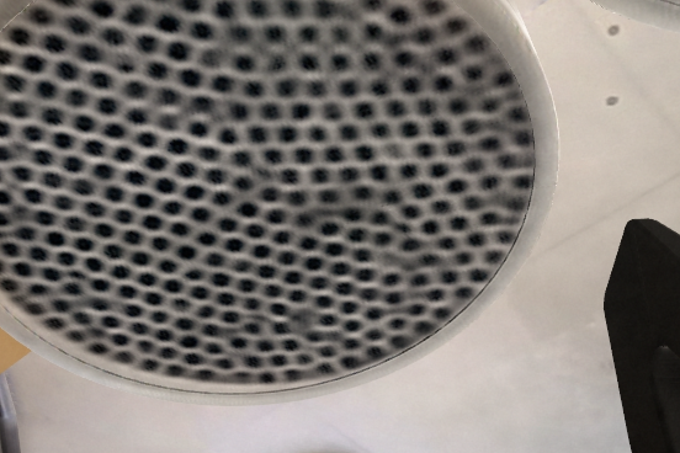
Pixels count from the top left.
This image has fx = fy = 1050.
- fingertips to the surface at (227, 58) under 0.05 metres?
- Yes
